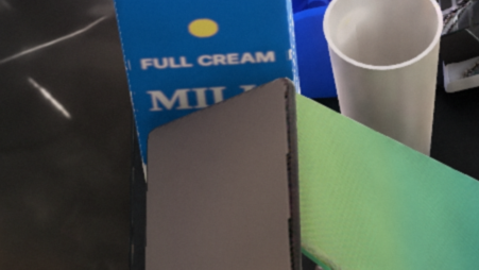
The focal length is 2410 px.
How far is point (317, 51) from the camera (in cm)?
145.7
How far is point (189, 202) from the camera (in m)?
1.295
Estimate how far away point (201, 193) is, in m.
1.292
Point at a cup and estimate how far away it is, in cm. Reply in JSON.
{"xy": [366, 43], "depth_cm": 140.9}
